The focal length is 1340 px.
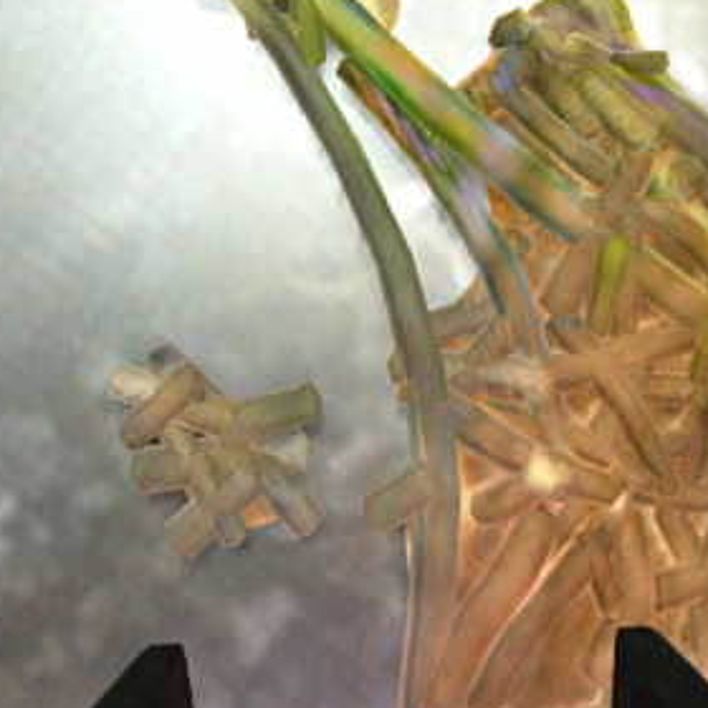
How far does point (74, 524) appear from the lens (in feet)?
0.55

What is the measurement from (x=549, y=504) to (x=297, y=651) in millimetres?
36

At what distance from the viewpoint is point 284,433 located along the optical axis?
16.3 centimetres

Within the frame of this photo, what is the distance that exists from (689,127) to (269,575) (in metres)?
0.07

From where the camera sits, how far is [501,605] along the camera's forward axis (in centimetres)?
15.9

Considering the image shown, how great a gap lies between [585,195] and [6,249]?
71 mm

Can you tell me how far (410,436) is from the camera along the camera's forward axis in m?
0.16

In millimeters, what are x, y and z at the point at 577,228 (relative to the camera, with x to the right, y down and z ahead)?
(27, -15, 159)

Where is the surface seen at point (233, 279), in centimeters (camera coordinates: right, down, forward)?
(-1.5, -0.9, 16.6)

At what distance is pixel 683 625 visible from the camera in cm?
16.1

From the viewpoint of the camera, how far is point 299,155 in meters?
0.17

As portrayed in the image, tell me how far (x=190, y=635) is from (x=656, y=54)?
0.09m

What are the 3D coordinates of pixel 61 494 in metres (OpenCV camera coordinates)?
(-0.036, 0.017, 0.167)

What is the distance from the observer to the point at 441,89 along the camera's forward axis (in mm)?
160

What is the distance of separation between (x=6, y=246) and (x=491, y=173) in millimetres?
61

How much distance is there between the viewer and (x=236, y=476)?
16.1cm

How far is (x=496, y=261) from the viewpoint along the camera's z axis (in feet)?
0.52
